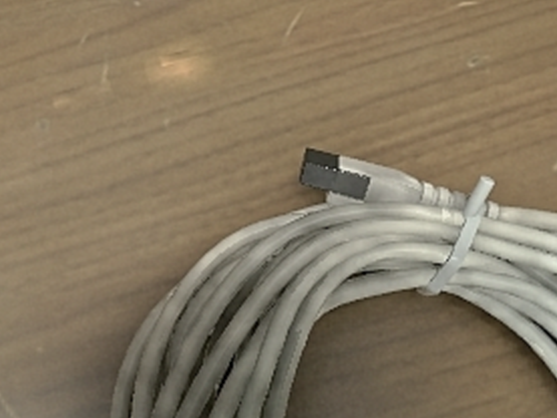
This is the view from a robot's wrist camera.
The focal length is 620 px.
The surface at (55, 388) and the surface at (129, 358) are 1 inch apart.
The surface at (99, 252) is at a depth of 7 inches.
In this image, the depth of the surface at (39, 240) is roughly 7 inches.
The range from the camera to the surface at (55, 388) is 7 inches.
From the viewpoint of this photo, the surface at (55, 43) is 8 inches away.
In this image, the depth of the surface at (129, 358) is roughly 7 inches.
